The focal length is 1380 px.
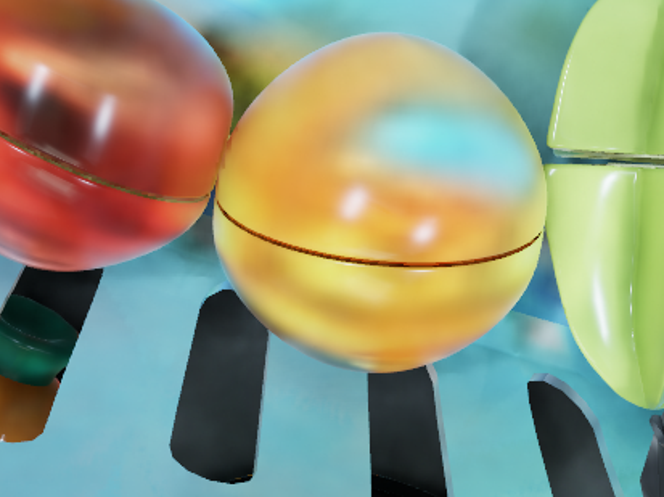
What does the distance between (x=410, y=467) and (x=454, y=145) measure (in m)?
0.094

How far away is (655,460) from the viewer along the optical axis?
0.127m

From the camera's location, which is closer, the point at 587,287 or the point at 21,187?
the point at 21,187

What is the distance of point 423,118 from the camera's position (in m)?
0.220

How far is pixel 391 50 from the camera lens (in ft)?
0.747

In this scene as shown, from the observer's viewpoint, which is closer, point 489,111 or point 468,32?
point 489,111

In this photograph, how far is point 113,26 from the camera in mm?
217

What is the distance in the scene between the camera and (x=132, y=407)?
0.217m

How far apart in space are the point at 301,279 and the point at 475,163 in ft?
0.108

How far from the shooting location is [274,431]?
0.225 m

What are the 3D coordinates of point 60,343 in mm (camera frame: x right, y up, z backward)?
(-51, -18, -255)

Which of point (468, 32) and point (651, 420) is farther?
point (468, 32)

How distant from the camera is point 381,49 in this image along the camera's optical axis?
22.8 centimetres

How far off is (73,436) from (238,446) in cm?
8.6

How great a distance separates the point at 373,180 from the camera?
216mm

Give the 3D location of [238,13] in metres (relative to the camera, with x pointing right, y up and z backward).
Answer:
(-0.018, 0.045, -0.265)

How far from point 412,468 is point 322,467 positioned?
73mm

